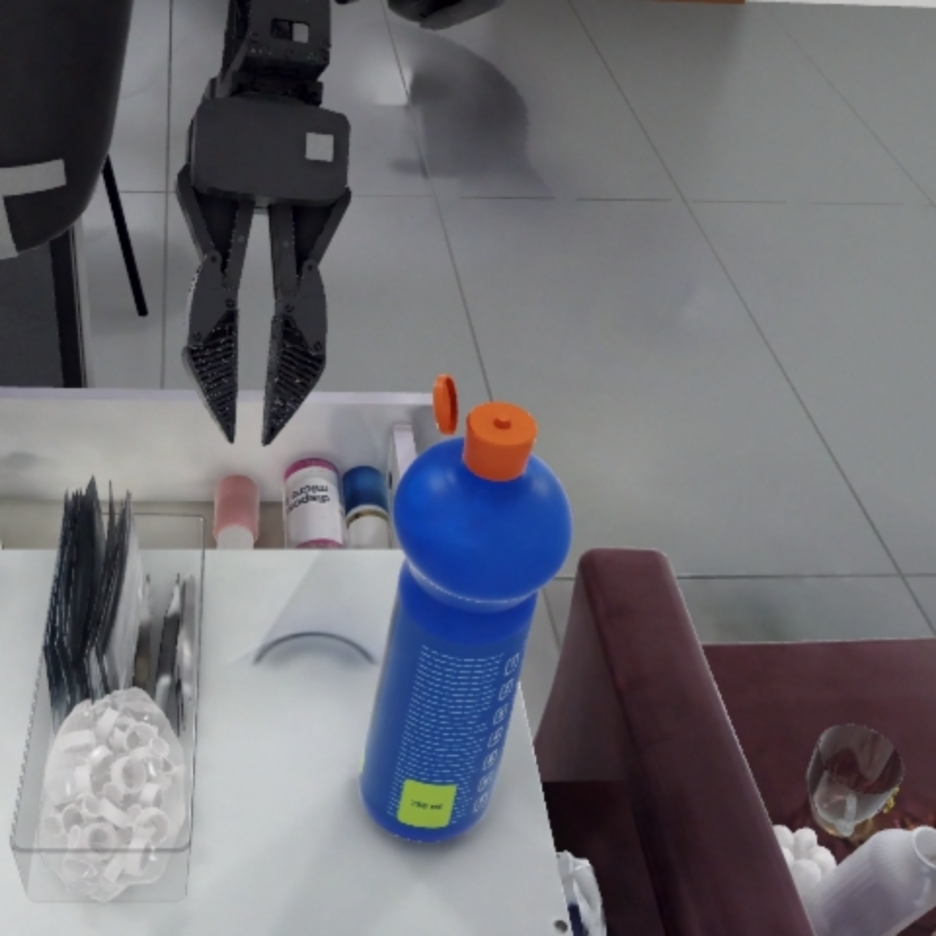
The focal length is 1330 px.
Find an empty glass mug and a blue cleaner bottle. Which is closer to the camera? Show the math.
Empty glass mug: pixel (849, 788), depth ≈ 128.7 cm
Blue cleaner bottle: pixel (445, 757), depth ≈ 64.5 cm
Depths: 64.5 < 128.7
Answer: blue cleaner bottle
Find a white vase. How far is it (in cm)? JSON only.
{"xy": [911, 884], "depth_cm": 112.2}
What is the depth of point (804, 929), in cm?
99.5
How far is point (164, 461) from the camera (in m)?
1.056
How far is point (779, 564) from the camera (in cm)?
229.3
